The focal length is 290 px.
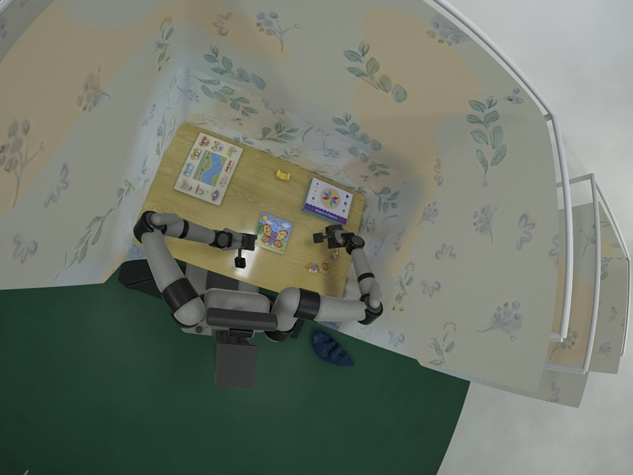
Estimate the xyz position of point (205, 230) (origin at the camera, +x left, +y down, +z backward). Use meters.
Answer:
(0.368, -0.024, -0.905)

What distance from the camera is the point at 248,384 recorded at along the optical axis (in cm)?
69.4

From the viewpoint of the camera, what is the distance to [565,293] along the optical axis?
0.461 m

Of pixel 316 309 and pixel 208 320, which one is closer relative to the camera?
pixel 208 320

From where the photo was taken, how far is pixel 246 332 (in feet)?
2.156

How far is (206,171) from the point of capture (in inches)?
46.62

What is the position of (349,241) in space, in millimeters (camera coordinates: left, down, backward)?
(-124, 14, -1077)

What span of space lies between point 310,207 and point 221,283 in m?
0.776

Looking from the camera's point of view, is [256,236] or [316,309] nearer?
[316,309]

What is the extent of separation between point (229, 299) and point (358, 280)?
1.471 ft

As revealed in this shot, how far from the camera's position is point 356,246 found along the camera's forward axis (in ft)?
3.487

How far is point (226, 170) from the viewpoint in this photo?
121.8 centimetres

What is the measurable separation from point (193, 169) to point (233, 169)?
0.183 meters

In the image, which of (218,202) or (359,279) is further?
(218,202)

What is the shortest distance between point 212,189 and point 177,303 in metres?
0.677

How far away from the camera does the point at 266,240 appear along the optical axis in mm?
1254

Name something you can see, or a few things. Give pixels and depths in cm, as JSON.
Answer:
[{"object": "cream vehicle puzzle board", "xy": [206, 165], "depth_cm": 118.7}, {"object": "butterfly puzzle board", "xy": [281, 241], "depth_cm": 127.9}]

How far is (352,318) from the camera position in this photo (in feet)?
2.756
